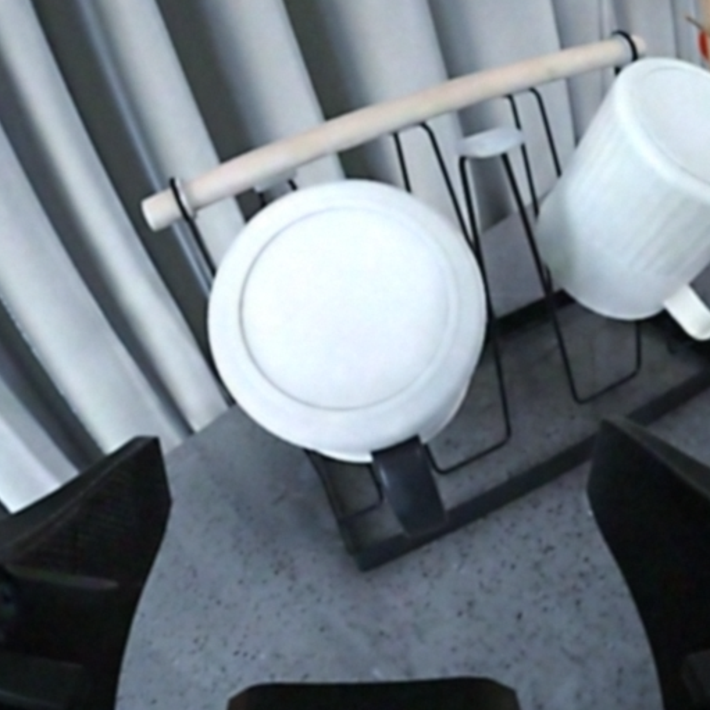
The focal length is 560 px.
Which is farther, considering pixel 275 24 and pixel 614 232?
pixel 275 24

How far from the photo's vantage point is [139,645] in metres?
0.248

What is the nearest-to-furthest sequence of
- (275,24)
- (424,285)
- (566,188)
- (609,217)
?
(424,285) → (609,217) → (566,188) → (275,24)

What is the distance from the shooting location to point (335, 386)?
163 mm

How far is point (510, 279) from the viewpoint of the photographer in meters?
0.423

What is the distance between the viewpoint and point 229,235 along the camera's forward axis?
36.3 cm

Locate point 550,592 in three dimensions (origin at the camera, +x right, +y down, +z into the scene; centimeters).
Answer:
(7.8, 9.7, 20.4)

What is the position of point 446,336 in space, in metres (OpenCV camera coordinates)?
(0.027, -0.005, 0.161)

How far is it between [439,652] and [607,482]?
0.130 m

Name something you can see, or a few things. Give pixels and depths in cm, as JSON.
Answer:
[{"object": "white ribbed cup", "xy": [705, 149], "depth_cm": 16.1}, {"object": "black cup rack", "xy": [352, 132], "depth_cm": 21.3}]

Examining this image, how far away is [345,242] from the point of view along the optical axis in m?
0.171

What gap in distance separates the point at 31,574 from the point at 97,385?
292 millimetres

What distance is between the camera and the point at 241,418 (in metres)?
0.390

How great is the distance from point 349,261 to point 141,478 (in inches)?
3.58

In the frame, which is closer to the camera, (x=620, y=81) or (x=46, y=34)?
(x=620, y=81)

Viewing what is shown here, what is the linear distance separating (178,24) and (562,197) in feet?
1.003

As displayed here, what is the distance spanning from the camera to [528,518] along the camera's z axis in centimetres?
23.9

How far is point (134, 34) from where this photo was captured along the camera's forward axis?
0.281m
